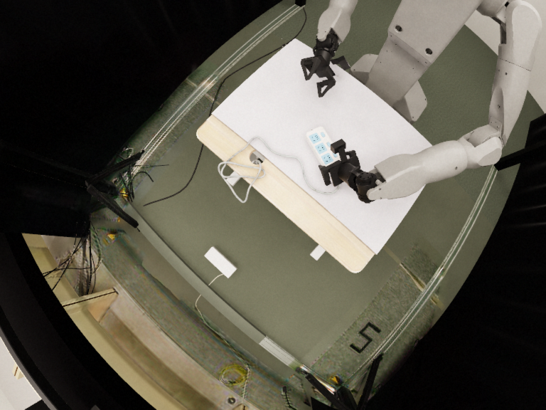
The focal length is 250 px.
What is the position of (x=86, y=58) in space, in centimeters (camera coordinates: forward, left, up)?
(84.3, 89.9, 70.4)

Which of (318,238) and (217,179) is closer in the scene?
(318,238)

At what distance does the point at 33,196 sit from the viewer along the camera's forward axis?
3.223 ft

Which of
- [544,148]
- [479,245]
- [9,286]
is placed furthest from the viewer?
[479,245]

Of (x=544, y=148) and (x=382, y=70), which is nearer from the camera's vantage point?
(x=382, y=70)

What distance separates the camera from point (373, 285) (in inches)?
57.21

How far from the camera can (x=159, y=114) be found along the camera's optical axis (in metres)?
1.630

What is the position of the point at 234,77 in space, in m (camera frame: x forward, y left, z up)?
(1.648, 0.272, 0.909)

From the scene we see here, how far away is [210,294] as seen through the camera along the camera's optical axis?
143.8cm

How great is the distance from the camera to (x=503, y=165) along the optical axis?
1395 mm

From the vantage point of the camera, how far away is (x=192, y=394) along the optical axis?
1380 mm

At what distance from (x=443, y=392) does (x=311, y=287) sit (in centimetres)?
103.1

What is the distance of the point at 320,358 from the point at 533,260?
1.492 metres

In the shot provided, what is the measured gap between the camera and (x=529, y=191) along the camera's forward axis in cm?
122.4

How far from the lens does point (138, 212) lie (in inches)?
60.71

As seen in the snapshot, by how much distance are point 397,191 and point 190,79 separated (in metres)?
1.666

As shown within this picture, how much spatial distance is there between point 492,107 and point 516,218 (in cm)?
138.5

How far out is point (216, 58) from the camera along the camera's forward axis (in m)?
1.677

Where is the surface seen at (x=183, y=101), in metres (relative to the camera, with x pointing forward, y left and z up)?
(1.637, 0.644, 0.741)

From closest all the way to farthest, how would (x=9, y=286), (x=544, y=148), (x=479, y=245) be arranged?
(x=9, y=286)
(x=544, y=148)
(x=479, y=245)

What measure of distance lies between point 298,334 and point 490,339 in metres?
1.146

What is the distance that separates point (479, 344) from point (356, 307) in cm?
81.7

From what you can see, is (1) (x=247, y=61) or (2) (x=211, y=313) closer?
(2) (x=211, y=313)
